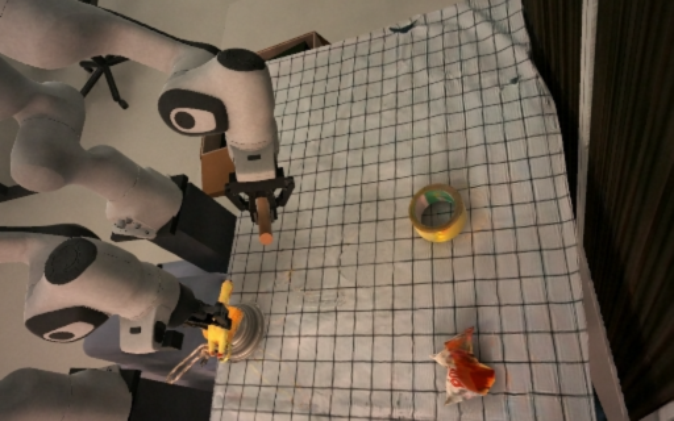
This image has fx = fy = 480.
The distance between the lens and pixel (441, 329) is 850 mm.
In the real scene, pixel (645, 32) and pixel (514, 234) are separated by 452 mm, point to point.
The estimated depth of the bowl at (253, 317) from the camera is 990 mm.
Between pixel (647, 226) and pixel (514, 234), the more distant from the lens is pixel (514, 234).
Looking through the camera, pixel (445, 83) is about 1082 mm away.
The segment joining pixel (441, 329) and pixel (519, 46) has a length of 629 mm.
